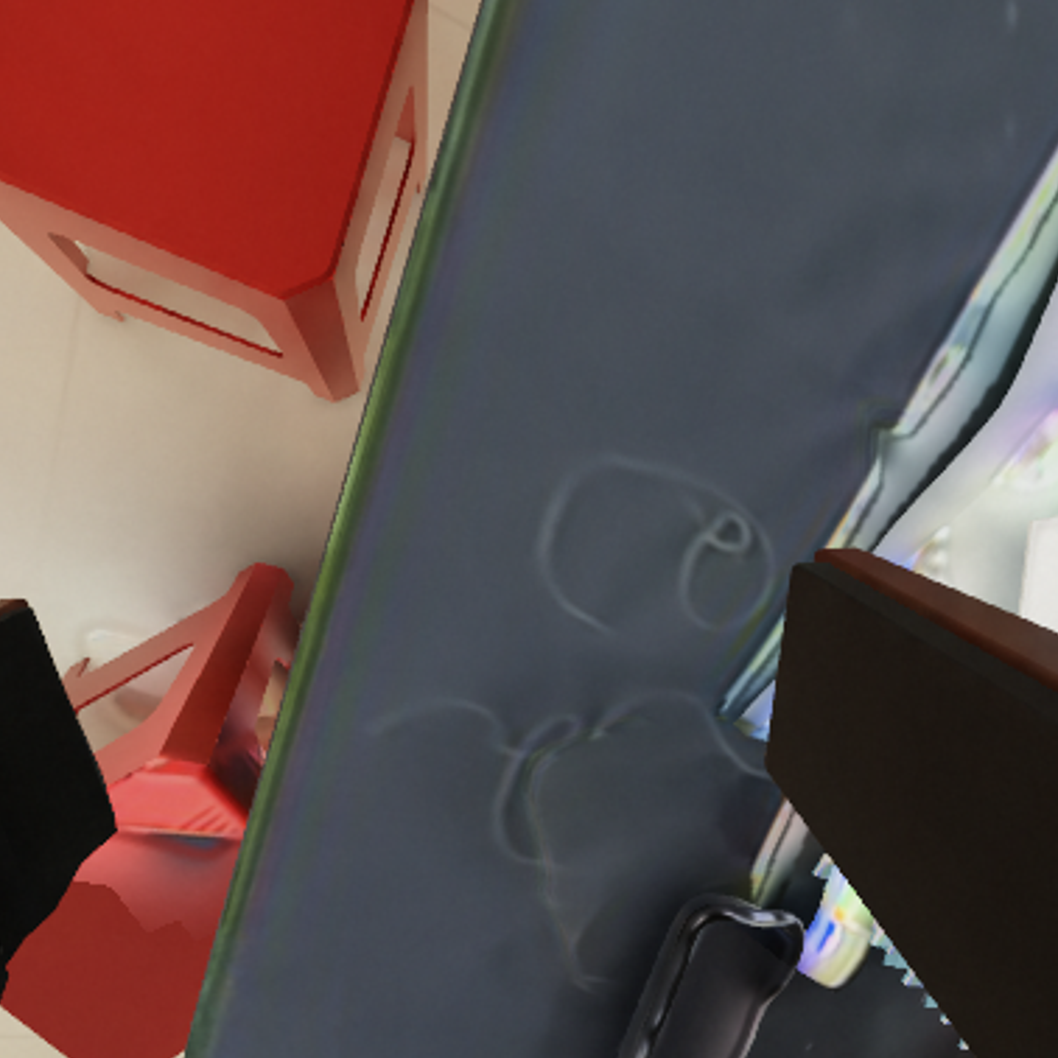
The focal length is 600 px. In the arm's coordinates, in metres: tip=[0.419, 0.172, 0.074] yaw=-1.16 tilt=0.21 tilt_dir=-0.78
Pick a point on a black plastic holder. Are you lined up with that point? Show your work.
Black plastic holder: at (675, 1056)
Going straight down, the gripper lands at: (377, 517)
Offset right in the picture ≈ 0.102 m
Offset up in the picture ≈ -0.246 m
Picture right, in the arm's axes = (cos(yaw), sin(yaw)) = (cos(-1.16), sin(-1.16)) = (0.399, -0.917)
Picture up, in the arm's axes = (-sin(yaw), cos(yaw)) = (0.917, 0.399)
Move = offset right × picture right + offset up × picture up = 0.102 × (0.399, -0.917) + (-0.246) × (0.917, 0.399) = (-0.185, -0.192) m
Goal = tip + move = (0.419, 0.172) + (-0.185, -0.192) = (0.234, -0.020) m
Distance to move = √((-0.185)² + (-0.192)²) = 0.267 m
Lined up (within 0.02 m)? 0.267 ≥ 0.02, so no
